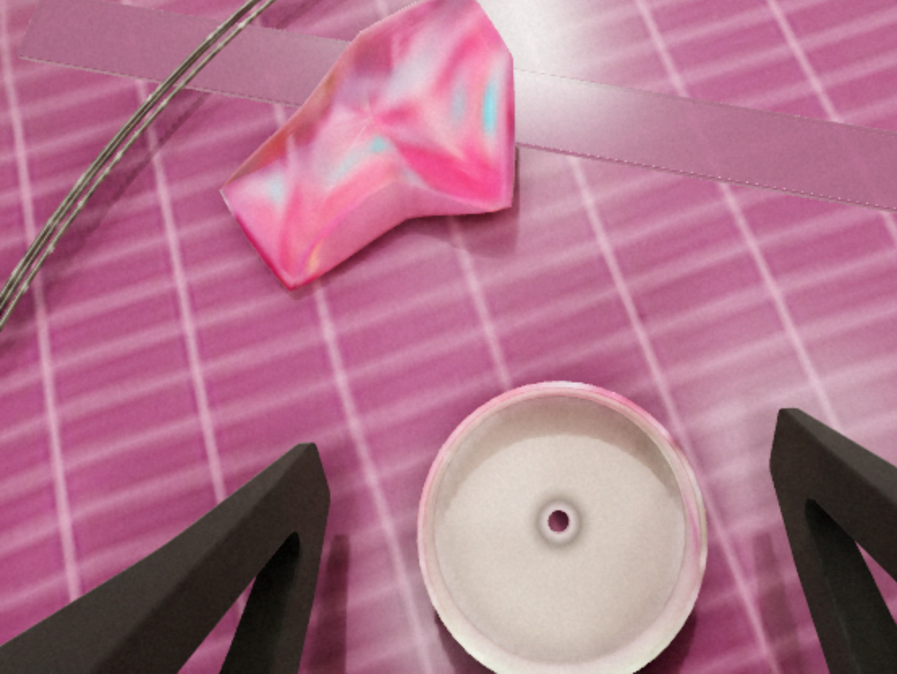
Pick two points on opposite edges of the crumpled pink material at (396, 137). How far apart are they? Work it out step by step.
Real size ~ 7.1 cm
Opposite edges: (234, 219), (514, 79)
Size in the image = sqrt((514 - 234)**2 + (219 - 79)**2) = 313 px
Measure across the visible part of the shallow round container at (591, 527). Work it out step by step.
Real size ~ 5.2 cm
Opposite edges: (418, 527), (707, 527)
Size in the image = 707 - 418 = 289 px
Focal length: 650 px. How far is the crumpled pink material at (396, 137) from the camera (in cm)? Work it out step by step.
Depth = focal length * real size / size in the image = 650 * 7.1 / 313 = 14.7 cm
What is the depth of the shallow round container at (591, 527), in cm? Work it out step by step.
Depth = focal length * real size / size in the image = 650 * 5.2 / 289 = 11.7 cm
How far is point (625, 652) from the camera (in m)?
0.117
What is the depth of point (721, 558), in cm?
12.9
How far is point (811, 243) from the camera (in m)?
0.145
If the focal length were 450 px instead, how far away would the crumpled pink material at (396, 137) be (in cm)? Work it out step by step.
Depth = focal length * real size / size in the image = 450 * 7.1 / 313 = 10.2 cm
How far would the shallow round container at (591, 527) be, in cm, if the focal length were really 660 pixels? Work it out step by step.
Depth = focal length * real size / size in the image = 660 * 5.2 / 289 = 11.9 cm
